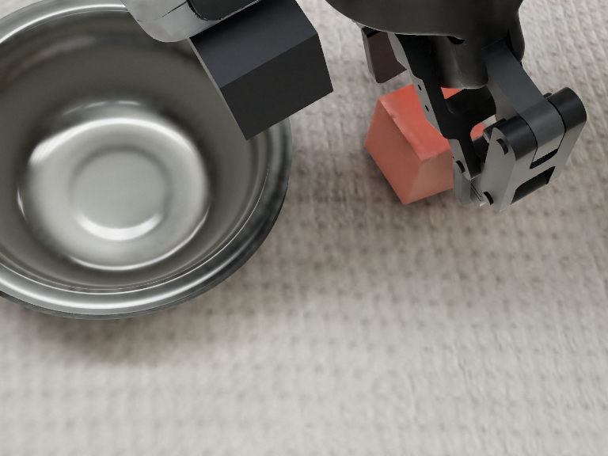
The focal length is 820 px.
<question>depth from camera for the spot at column 33, row 65
A) 12.8 inches B) 6.1 inches</question>
<answer>A</answer>
<question>depth of the spot at column 266, row 160
A) 6.1 inches B) 3.1 inches C) 12.1 inches D) 1.6 inches</question>
<answer>C</answer>
<question>Give the depth of the spot at column 210, row 98 relative to the camera.
A) 9.0 inches B) 29.4 inches C) 13.3 inches D) 19.8 inches</question>
<answer>C</answer>
<question>So which is further, the spot at column 370, row 213 or the spot at column 469, row 96?
A) the spot at column 370, row 213 B) the spot at column 469, row 96</question>
<answer>A</answer>
